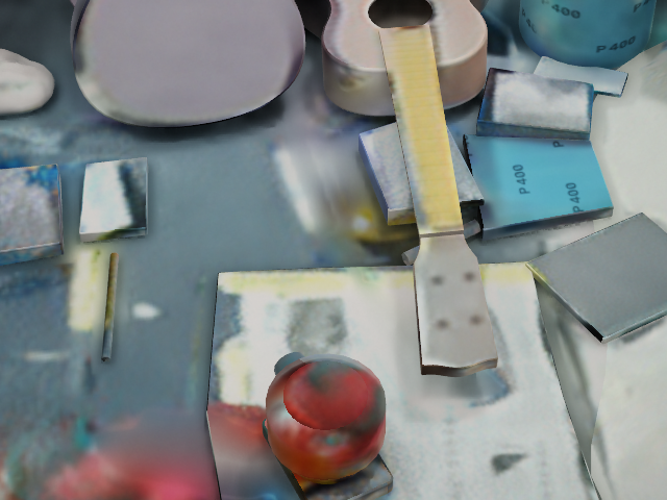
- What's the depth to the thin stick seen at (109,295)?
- 1.65 meters
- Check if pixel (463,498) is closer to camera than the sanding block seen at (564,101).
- yes
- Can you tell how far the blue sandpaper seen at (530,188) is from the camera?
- 1.72 meters
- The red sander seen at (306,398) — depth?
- 1.47 meters
